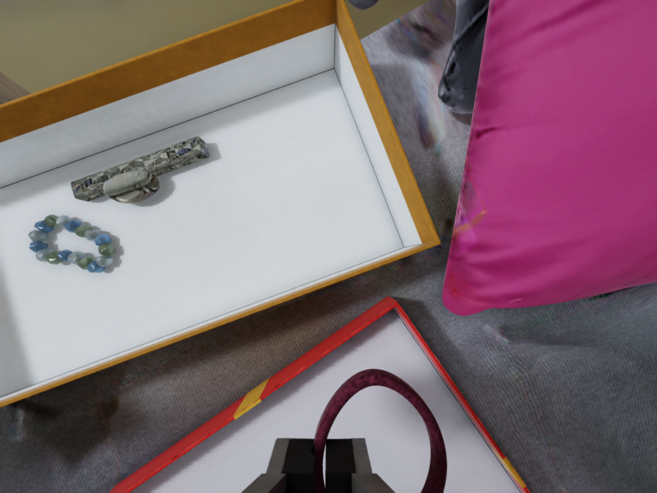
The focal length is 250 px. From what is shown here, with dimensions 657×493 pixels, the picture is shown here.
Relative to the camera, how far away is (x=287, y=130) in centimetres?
21.2

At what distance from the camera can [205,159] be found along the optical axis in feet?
0.693

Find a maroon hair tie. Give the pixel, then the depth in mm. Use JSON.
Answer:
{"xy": [436, 482], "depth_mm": 86}

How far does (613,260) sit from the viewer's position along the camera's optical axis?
5.74 inches

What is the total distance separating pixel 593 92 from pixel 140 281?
0.303 meters

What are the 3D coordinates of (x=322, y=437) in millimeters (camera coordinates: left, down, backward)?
(2, 67, -86)

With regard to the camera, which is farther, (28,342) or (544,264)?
(28,342)

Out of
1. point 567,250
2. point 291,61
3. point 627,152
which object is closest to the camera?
point 627,152

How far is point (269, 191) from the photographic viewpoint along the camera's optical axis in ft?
0.686

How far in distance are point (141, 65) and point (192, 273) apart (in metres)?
0.145

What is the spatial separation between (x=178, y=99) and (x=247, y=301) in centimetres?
16.6

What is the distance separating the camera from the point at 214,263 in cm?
20.6

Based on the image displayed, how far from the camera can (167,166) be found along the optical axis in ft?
0.658

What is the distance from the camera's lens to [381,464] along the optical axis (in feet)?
0.640

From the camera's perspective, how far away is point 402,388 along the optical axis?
3.42 inches

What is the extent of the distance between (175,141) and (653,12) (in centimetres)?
27.8

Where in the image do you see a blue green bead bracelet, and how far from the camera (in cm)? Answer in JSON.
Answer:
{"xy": [103, 247], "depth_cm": 19.8}

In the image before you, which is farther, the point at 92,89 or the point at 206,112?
the point at 206,112

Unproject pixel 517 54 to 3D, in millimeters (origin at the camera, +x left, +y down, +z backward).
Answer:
(-87, -89, -114)
